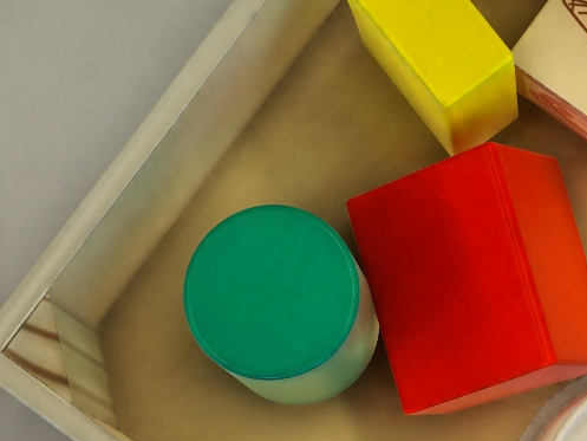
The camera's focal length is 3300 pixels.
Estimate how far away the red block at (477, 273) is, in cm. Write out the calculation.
Actual size: about 4.3 cm
Endpoints: (445, 159), (512, 394)
Apparent size = sqrt((512 - 445)^2 + (394 - 159)^2) = 244 px
Distance = focal length * actual size / apparent size = 3300 * 4.3 / 244 = 58.2 cm
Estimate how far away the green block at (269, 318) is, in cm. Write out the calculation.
Actual size: about 2.8 cm
Endpoints: (222, 366), (344, 243)
Apparent size = sqrt((344 - 222)^2 + (366 - 243)^2) = 173 px
Distance = focal length * actual size / apparent size = 3300 * 2.8 / 173 = 53.4 cm
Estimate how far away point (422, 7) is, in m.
0.538
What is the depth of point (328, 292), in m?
0.533
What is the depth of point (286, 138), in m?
0.597
